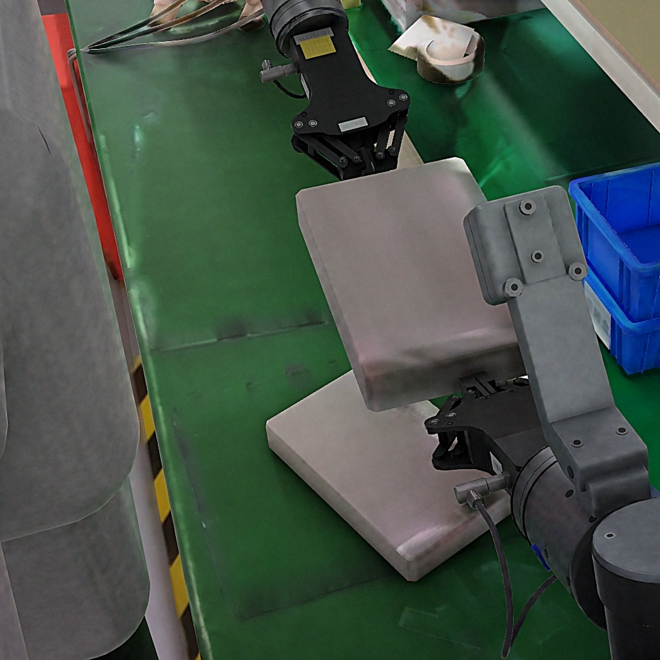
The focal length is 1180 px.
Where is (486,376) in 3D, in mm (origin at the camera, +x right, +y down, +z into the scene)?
(90, 27, 677)

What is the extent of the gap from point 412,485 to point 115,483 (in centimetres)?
40.7

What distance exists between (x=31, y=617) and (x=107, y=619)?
0.043m

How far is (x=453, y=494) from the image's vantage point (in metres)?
0.907

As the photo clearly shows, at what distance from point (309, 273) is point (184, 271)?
0.127m

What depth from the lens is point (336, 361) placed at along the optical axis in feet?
3.512

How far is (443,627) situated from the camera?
85.4 centimetres

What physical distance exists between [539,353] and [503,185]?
0.777 metres

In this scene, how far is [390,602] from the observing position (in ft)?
2.867

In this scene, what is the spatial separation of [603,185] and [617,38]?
1.285ft

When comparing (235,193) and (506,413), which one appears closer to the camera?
(506,413)

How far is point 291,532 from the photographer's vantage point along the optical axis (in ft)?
3.050

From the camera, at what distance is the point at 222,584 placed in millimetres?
898

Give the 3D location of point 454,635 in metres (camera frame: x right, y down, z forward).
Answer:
(0.090, 0.220, 0.848)

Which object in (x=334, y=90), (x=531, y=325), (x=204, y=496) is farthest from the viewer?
(x=204, y=496)

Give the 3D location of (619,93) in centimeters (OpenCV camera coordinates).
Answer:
(33.4, -27.3, 136.5)

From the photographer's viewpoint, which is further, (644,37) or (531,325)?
(644,37)

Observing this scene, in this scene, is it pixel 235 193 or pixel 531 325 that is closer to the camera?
pixel 531 325

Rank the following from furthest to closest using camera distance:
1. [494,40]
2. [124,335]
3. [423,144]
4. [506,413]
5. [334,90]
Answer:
[124,335]
[494,40]
[423,144]
[334,90]
[506,413]

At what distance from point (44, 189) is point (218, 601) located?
0.510 metres

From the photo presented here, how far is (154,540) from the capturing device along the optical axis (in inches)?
74.57

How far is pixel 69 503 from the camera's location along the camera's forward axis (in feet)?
1.749

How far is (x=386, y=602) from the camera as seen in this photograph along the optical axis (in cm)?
87.4
